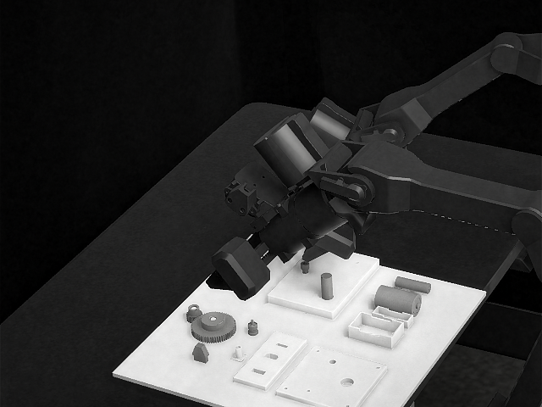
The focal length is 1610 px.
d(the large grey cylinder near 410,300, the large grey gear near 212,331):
0.28 m
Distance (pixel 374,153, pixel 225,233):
0.79 m
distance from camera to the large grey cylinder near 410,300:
2.23 m
